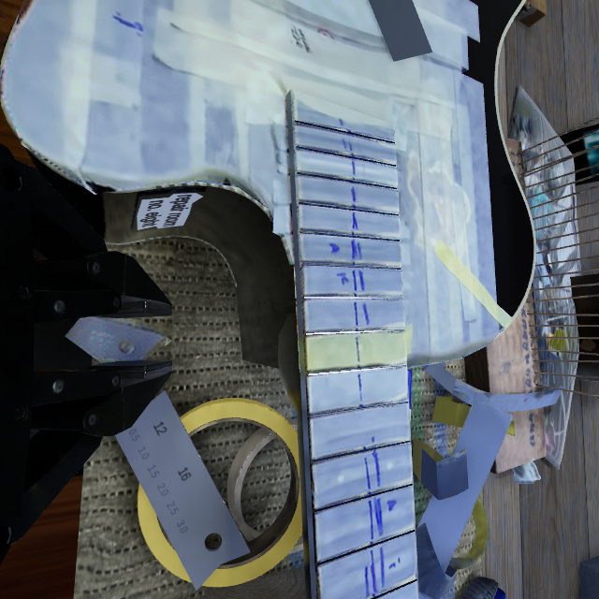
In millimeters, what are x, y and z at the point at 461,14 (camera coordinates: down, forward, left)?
(-170, 216, -97)

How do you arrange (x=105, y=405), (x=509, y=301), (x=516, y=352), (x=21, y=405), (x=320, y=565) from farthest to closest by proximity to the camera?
1. (x=516, y=352)
2. (x=509, y=301)
3. (x=320, y=565)
4. (x=105, y=405)
5. (x=21, y=405)

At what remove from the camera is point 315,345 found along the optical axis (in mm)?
151

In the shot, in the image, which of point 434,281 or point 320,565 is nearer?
point 320,565

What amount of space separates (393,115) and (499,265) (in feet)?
0.345

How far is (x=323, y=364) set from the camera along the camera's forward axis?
0.151m

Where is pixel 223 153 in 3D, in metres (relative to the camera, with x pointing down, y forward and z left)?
(-0.058, 0.145, 0.031)

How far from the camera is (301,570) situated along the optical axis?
24.3 centimetres

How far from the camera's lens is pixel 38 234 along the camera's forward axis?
114 mm

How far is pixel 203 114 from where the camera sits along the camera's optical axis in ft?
0.469

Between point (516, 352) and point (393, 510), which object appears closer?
point (393, 510)

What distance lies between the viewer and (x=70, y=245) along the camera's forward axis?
0.118m

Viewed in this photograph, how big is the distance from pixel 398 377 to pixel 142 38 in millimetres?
172

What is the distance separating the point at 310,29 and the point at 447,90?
0.088 metres

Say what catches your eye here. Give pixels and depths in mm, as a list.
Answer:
- wooden fret wire holder board [507,365]: 318 mm
- blue-grey gauge plate [173,483]: 195 mm
- yellow masking tape roll [284,536]: 204 mm
- grey-brown tape roll [255,442]: 227 mm

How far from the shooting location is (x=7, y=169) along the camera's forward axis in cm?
7.5

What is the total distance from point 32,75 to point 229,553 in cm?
23.0

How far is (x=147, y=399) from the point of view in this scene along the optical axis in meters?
0.141
